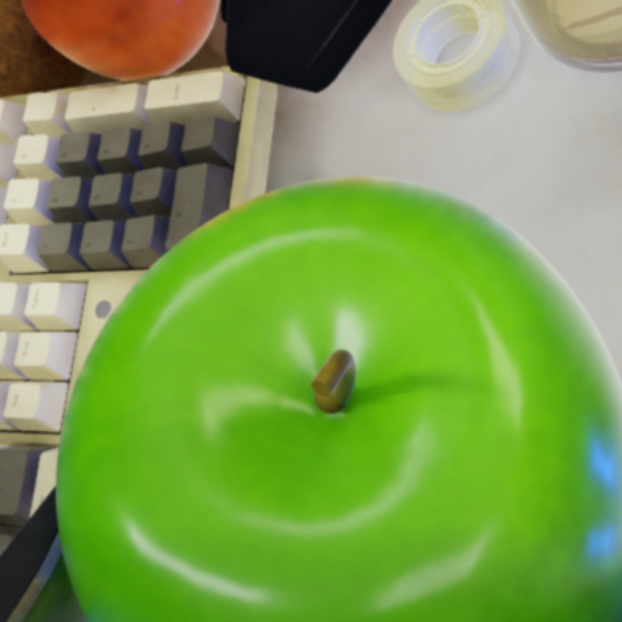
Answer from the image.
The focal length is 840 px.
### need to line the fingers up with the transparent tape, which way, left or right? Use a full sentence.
The side of the gripper that the transparent tape is on is the right.

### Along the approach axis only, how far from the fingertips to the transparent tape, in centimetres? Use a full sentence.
The transparent tape lies ahead of the gripper tips, along the gripper axis, by 20.9 cm.

